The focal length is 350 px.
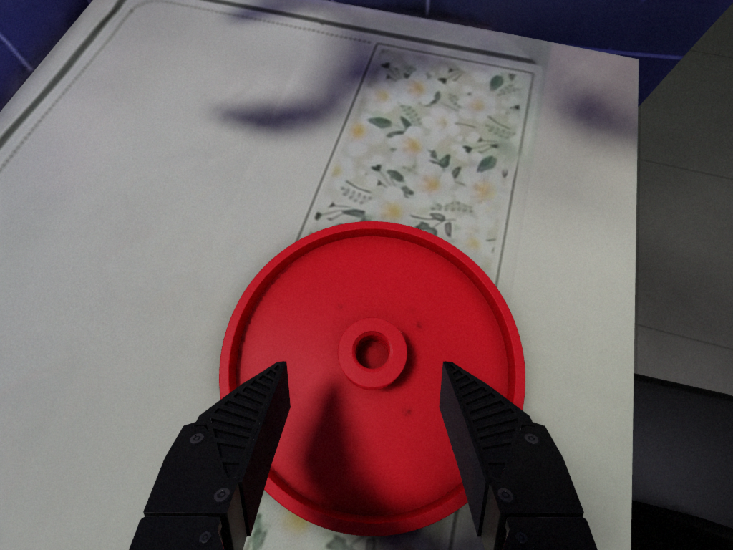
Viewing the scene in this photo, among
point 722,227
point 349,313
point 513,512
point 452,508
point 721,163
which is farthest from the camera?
point 721,163

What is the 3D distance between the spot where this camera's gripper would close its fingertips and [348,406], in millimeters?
59

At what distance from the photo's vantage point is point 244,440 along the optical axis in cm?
12.6

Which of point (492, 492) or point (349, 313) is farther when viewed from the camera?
point (349, 313)

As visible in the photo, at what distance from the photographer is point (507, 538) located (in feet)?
0.304

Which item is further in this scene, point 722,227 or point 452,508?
point 722,227

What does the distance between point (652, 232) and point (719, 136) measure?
0.511m

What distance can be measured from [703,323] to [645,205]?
395mm

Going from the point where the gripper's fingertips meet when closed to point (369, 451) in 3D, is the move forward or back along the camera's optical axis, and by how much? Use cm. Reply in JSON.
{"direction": "forward", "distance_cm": 3.7}

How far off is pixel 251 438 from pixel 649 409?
0.768 meters

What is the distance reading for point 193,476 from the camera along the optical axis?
111 mm

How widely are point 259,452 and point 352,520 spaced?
0.106 meters

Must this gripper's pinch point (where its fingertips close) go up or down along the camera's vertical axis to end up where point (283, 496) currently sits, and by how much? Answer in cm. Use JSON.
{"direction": "down", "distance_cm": 7.5}

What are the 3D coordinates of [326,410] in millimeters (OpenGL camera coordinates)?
(-26, -88, -229)

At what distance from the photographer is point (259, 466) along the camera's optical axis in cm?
12.8

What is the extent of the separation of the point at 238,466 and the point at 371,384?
0.103m

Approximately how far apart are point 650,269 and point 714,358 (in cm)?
28.3

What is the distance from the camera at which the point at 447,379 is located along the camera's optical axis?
0.160 m

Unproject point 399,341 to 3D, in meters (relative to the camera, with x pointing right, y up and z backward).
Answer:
(0.020, -0.041, -0.216)

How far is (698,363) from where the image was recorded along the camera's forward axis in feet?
3.173

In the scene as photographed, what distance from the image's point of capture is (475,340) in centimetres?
24.5

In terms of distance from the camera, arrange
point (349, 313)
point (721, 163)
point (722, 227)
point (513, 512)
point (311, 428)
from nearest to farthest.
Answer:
1. point (513, 512)
2. point (311, 428)
3. point (349, 313)
4. point (722, 227)
5. point (721, 163)

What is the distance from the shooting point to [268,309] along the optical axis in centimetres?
25.3

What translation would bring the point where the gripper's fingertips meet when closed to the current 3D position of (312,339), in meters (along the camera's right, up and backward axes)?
(-0.037, 0.006, -0.062)

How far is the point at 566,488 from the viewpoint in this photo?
107 millimetres

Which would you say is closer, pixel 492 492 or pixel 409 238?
pixel 492 492

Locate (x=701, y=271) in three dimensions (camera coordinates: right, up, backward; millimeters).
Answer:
(1011, 12, -1063)
